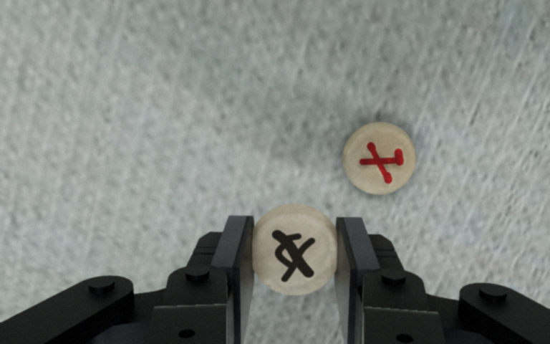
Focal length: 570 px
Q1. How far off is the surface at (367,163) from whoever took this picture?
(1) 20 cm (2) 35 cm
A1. 1

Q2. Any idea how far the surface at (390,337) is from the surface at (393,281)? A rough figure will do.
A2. 3 cm

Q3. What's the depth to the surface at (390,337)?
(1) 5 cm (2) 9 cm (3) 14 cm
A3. 2

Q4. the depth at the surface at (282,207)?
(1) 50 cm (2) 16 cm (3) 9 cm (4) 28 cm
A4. 2

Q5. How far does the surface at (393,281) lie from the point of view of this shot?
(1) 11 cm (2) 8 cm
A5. 1

